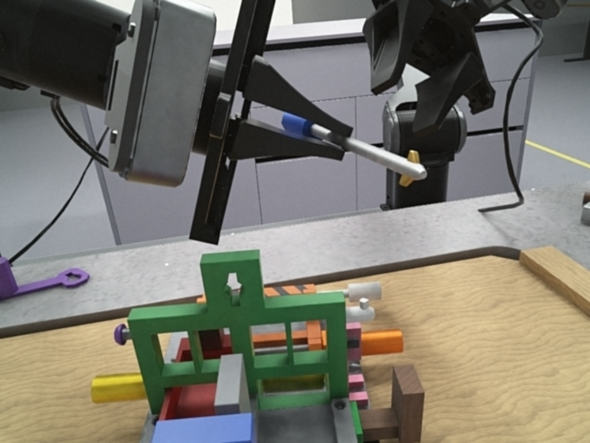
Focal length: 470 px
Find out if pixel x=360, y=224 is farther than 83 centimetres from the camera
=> No
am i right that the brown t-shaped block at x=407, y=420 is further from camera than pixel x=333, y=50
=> No
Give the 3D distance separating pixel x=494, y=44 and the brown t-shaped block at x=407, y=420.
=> 186.2 centimetres
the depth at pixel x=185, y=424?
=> 13.5 centimetres
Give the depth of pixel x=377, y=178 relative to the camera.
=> 192.8 centimetres
